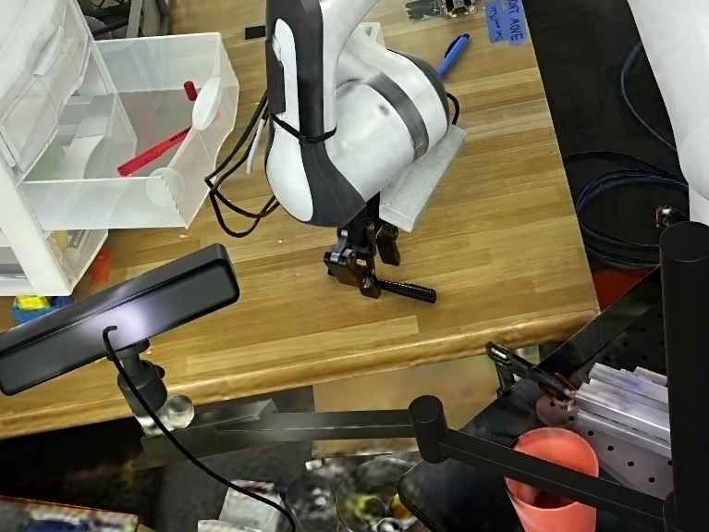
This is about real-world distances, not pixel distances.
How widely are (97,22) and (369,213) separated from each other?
78.4 centimetres

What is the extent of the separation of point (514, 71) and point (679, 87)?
0.791 m

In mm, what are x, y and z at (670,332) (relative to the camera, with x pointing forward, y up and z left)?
(654, -34, -162)

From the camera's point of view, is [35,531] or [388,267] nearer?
[388,267]

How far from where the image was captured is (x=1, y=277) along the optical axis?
145.9 cm

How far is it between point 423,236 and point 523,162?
160 millimetres

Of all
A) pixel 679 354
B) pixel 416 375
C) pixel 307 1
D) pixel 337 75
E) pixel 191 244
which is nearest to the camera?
pixel 679 354

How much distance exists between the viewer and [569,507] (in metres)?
1.064

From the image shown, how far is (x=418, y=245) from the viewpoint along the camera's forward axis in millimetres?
1466

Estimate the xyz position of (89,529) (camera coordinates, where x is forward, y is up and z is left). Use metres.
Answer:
(1.957, -0.403, 0.406)

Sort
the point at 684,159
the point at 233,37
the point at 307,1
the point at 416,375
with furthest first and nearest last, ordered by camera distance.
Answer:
the point at 416,375 → the point at 233,37 → the point at 307,1 → the point at 684,159

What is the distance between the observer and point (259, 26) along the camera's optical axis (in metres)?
1.847

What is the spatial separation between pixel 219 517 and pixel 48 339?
1.135 m

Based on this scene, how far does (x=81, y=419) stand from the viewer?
4.665 ft

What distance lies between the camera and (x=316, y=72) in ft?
3.314

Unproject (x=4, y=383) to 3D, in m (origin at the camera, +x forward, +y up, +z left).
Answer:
(0.847, -0.078, 0.232)

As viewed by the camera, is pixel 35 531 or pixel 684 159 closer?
pixel 684 159

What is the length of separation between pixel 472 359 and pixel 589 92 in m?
1.021

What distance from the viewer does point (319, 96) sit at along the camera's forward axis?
1.029 meters

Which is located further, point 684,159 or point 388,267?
point 388,267

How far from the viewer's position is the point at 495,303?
138.0 centimetres

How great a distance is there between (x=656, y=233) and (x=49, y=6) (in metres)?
1.399

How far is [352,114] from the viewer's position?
1110 mm
